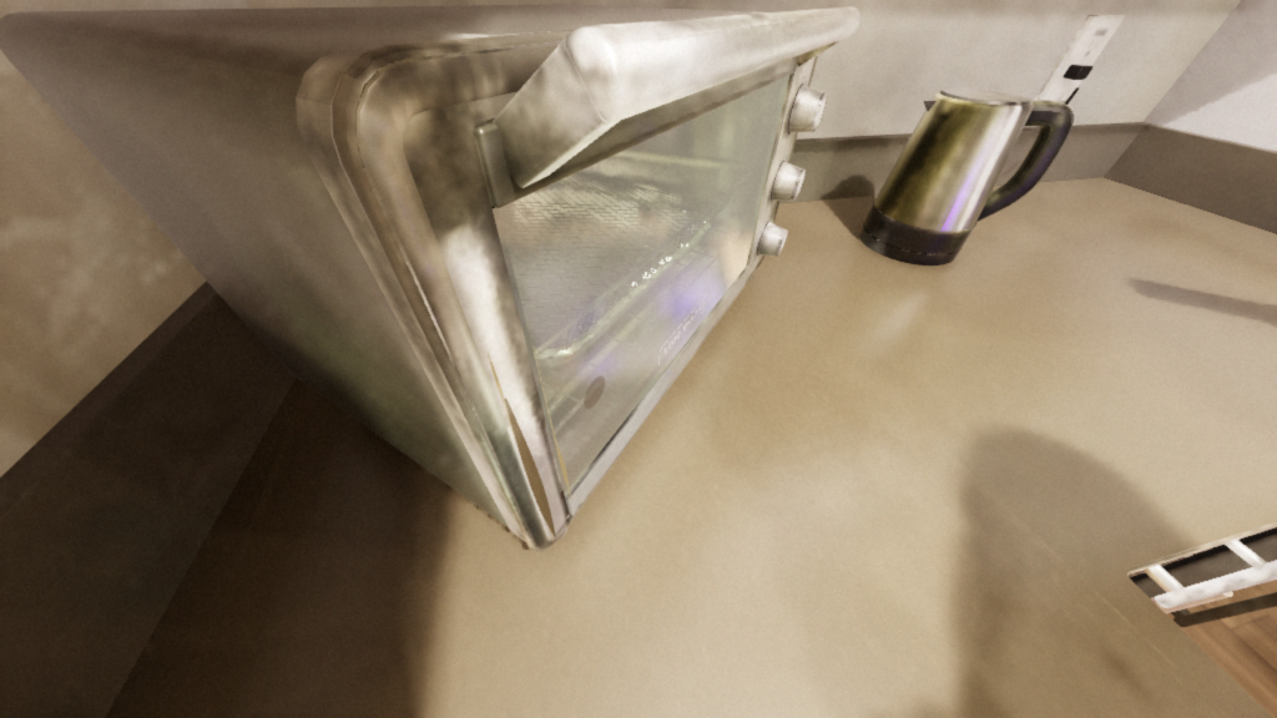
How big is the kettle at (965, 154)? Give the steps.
Physical span ~ 17.6 cm
Edges: (914, 129), (1033, 188)
Apparent span = sqrt((1033 - 914)**2 + (188 - 129)**2) = 133 px
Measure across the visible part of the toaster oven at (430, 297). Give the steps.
Physical span ~ 24.5 cm
Edges: (430, 6), (430, 470)
Apparent span = 470 - 6 = 464 px
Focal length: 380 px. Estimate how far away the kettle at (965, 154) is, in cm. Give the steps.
Depth = focal length * physical span / apparent span = 380 * 17.6 / 133 = 50.3 cm
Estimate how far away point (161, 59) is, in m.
0.111
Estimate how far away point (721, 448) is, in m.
0.332
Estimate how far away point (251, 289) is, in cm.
21.1
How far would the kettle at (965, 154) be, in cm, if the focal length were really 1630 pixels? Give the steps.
Depth = focal length * physical span / apparent span = 1630 * 17.6 / 133 = 215.7 cm
